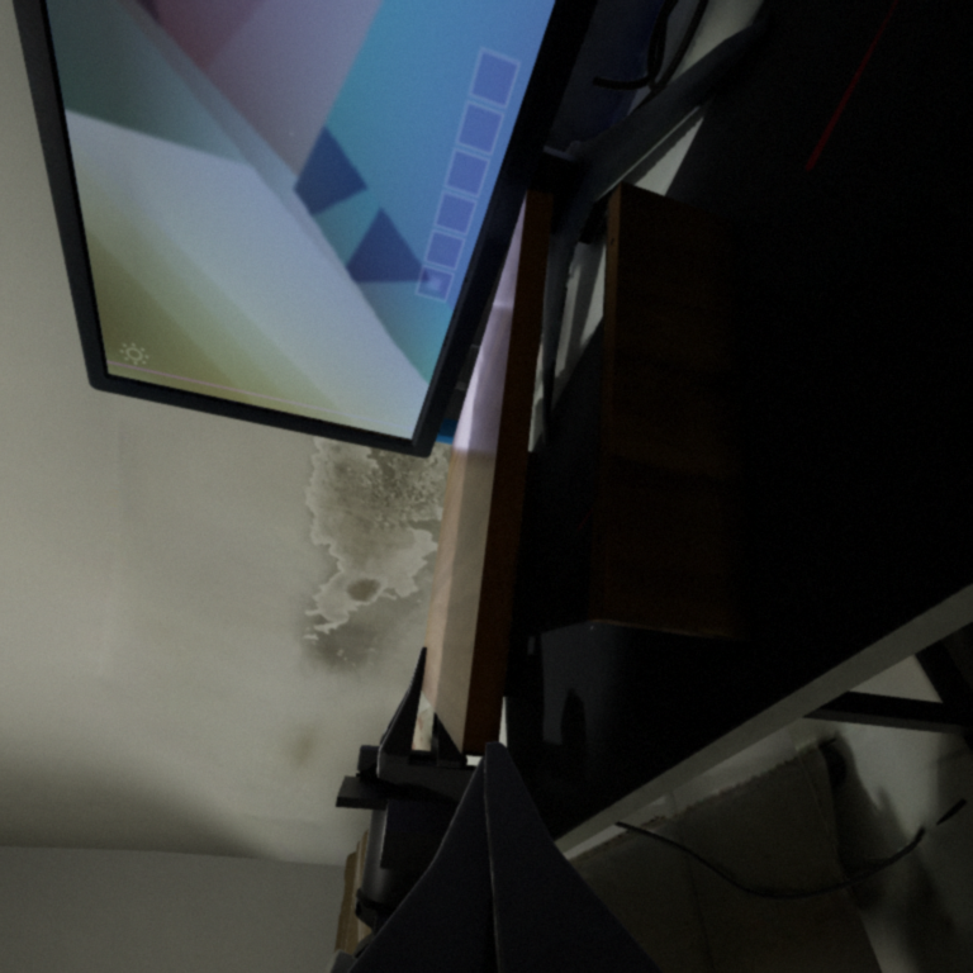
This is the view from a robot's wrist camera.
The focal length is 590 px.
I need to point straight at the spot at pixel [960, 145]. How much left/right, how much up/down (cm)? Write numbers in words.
Fifteen centimetres to the right, thirteen centimetres up.
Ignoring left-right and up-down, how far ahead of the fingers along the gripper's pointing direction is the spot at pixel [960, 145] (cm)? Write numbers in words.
Thirteen centimetres.
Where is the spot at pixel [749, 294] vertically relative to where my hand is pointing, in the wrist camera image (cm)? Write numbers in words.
Eight centimetres up.
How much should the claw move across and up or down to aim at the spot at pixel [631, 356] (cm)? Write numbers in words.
Six centimetres to the right, six centimetres up.
